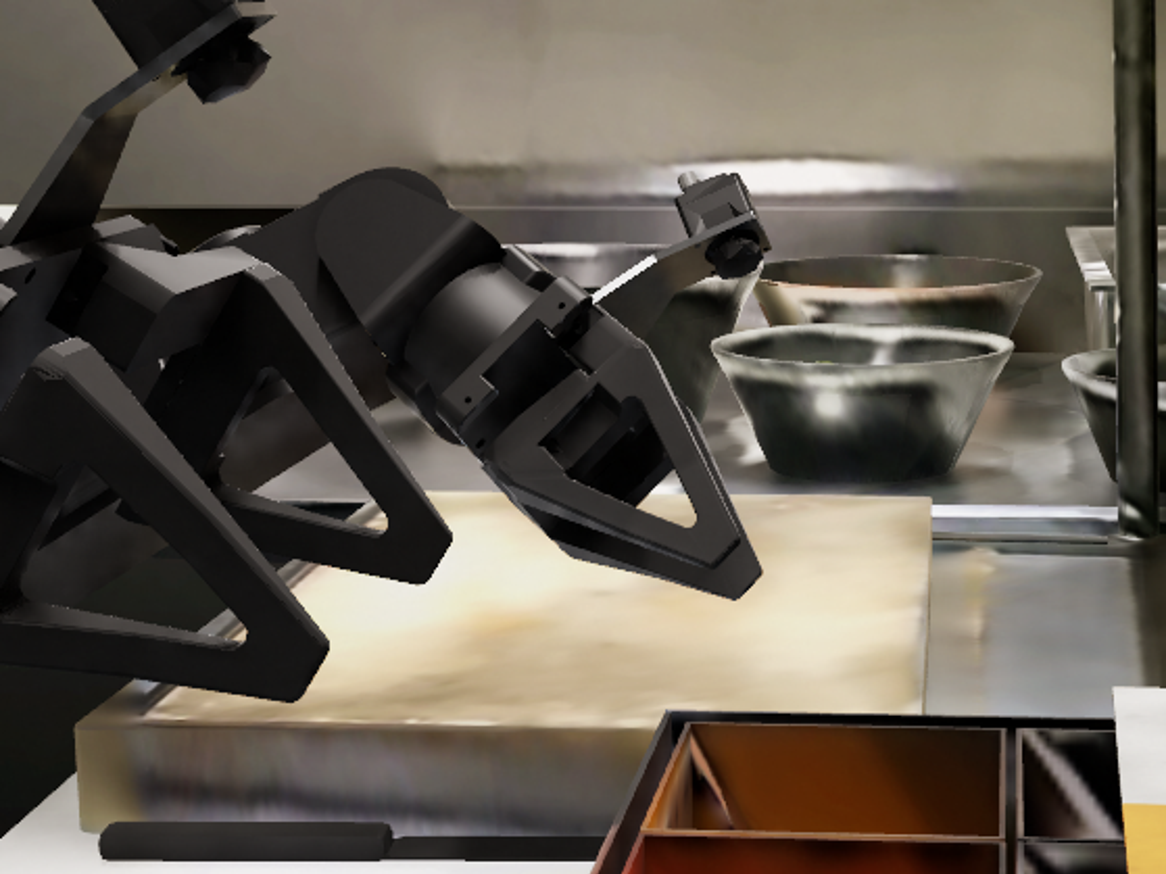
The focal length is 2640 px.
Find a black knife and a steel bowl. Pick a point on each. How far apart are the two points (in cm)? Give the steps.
Black knife: at (234, 845), depth ≈ 96.7 cm
Steel bowl: at (895, 401), depth ≈ 166.3 cm
Gap across the image ≈ 32.7 cm
Depth gap = 166.3 − 96.7 = 69.6 cm
Straight-line distance = √(gap across the image² + depth gap²) = √(32.7² + 69.6²) = 76.9 cm
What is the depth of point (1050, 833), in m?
0.784
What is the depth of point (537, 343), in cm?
90.4
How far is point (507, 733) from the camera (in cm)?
99.3
